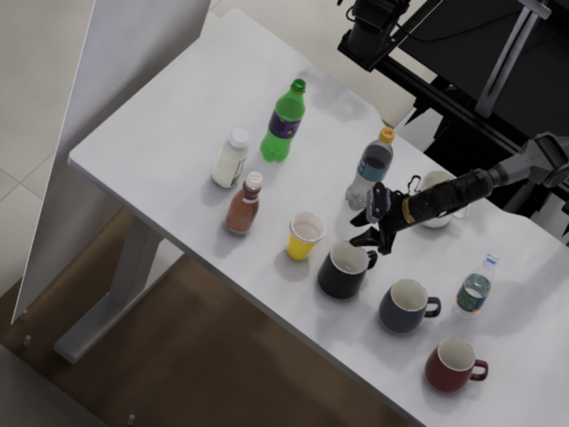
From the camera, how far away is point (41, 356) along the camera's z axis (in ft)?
16.86

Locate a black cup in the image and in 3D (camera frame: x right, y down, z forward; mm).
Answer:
[355, 263], at (145, 103, 4586)

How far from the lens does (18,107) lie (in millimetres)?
5547

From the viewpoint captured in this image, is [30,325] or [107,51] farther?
[30,325]

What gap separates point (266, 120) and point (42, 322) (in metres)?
0.80

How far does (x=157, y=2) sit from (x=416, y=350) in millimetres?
895

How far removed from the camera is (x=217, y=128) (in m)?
4.75

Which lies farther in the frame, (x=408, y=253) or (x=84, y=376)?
(x=84, y=376)

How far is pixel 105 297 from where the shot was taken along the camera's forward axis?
5.25 m

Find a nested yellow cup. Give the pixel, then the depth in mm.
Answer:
[305, 220], 4573 mm

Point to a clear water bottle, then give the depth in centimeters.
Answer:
(466, 296), 455.4 centimeters

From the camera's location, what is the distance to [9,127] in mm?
5505

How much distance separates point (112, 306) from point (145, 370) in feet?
0.57

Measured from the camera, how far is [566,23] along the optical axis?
5.13 meters

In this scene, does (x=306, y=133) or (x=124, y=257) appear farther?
(x=124, y=257)

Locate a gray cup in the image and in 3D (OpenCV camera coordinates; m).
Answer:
(401, 302), at (0.239, 0.182, 4.555)

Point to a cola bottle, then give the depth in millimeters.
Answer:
[374,156], 4556 millimeters

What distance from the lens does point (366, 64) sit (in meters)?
4.90

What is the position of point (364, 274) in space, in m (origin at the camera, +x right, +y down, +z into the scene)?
(0.161, 0.124, 4.519)

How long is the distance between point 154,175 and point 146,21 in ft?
1.05

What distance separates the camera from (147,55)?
4.81 meters

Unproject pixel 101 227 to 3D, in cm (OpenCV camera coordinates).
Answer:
(-43.7, 3.3, 535.0)

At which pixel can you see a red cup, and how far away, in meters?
(461, 360), 4.512 meters
